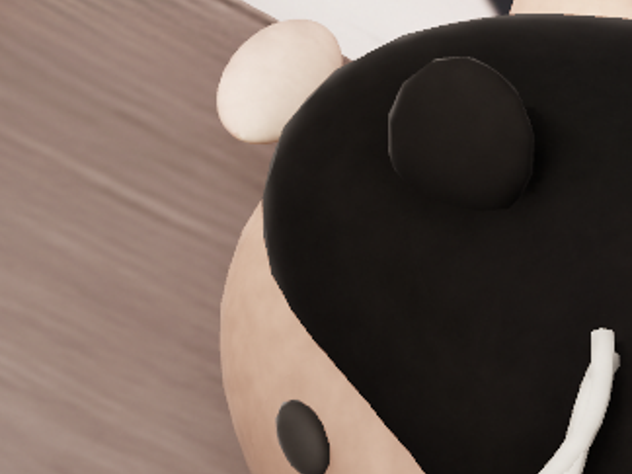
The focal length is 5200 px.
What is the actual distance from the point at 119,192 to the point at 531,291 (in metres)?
0.121

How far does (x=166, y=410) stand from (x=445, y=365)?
82mm

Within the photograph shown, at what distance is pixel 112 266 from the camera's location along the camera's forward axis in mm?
734

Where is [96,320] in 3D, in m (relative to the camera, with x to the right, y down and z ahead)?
(-0.031, 0.012, 0.724)

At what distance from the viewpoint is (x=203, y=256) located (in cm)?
74.3

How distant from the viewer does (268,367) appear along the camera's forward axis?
2.179 ft

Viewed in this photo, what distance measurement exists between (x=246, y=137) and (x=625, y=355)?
7.6 centimetres

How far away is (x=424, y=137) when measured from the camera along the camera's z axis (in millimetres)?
647

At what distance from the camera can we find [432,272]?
646 mm

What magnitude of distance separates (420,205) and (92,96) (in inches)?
4.79

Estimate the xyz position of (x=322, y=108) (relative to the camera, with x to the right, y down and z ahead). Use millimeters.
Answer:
(1, -17, 669)

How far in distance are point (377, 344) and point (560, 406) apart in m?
0.027

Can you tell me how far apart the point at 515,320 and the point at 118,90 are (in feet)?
0.458

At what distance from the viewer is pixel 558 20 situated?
676 mm

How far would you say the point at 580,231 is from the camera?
0.643 metres

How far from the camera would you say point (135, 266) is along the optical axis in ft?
2.414

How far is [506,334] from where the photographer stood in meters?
0.640

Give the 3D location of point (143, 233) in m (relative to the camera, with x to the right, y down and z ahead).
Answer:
(-0.025, -0.001, 0.742)
